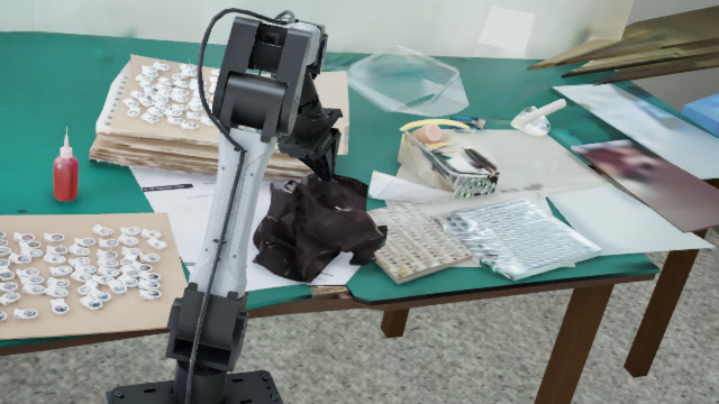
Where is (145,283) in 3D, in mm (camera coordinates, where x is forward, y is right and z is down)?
(1299, -307, 117)

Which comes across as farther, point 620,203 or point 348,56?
point 348,56

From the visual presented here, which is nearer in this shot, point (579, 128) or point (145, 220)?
point (145, 220)

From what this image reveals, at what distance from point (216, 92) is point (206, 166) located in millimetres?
598

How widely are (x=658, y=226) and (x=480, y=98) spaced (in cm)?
63.3

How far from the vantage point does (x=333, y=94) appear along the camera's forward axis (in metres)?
1.758

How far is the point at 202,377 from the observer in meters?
1.056

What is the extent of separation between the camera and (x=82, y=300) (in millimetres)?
1233

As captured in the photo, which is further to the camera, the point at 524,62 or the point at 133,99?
the point at 524,62

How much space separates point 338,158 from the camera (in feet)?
5.906

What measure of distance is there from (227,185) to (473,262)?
614 millimetres

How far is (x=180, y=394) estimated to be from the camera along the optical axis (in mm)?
1077

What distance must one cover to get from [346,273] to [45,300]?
45.4cm

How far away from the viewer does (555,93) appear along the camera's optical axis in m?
2.385

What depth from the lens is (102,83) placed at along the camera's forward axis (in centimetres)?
192.6

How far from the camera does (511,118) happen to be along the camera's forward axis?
85.36 inches

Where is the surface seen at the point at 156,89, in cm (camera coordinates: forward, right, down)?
(169.5, -38.0, -21.2)
